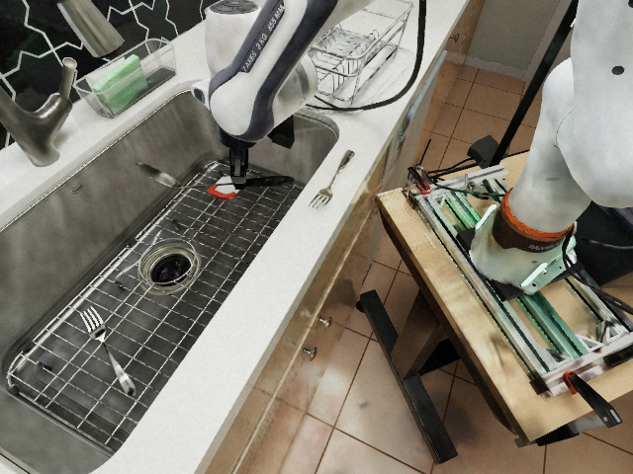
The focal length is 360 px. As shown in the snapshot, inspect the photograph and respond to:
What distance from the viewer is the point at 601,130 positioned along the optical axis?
0.390 meters

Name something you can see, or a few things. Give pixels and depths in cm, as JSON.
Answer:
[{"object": "clear sponge holder", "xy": [160, 62], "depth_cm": 79.9}, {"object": "serving spoon", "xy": [150, 172], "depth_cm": 78.0}, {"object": "sink bottom grid", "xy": [121, 287], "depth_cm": 78.9}, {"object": "metal dish rack", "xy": [408, 10], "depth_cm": 79.4}]

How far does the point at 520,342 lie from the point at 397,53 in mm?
755

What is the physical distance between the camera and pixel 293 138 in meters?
0.636

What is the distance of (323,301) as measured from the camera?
2.615ft

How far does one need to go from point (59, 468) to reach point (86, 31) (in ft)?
1.768

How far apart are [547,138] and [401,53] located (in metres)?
0.547

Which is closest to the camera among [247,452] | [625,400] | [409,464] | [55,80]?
[247,452]

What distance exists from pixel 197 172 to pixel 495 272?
774 millimetres

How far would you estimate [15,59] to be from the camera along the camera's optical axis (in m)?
0.672

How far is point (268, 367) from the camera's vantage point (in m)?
0.584

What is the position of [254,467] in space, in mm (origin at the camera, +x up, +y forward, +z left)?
(-476, 744, 125)

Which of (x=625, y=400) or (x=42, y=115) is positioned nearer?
(x=42, y=115)

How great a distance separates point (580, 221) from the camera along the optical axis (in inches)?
27.82

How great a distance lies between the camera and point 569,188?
0.525 meters

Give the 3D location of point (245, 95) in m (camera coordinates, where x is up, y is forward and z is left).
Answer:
(0.177, 0.450, 0.087)

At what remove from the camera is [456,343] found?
0.737 m

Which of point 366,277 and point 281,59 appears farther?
point 366,277
